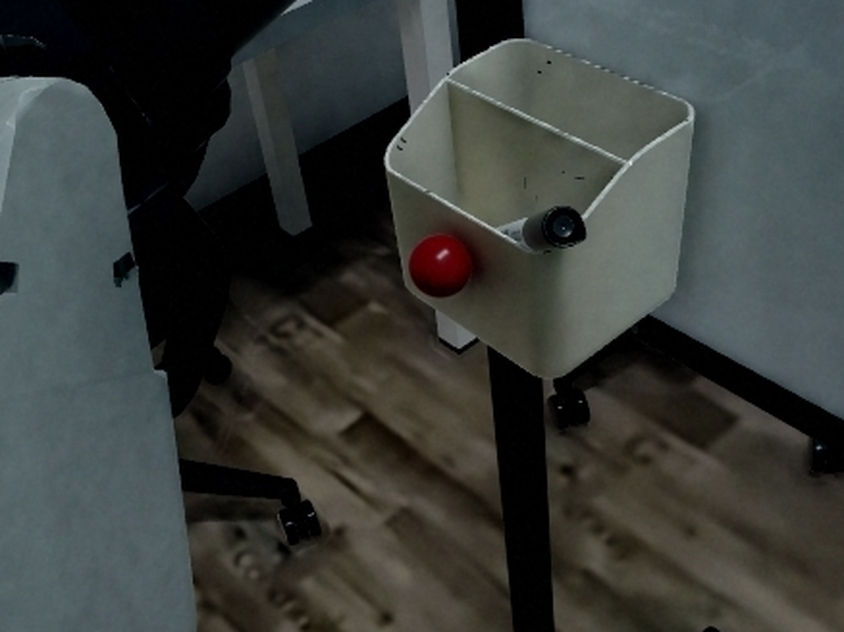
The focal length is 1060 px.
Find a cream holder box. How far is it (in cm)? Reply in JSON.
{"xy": [451, 172], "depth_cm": 56.4}
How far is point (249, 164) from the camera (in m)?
2.163
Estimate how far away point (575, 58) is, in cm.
52.4
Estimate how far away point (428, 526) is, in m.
1.550
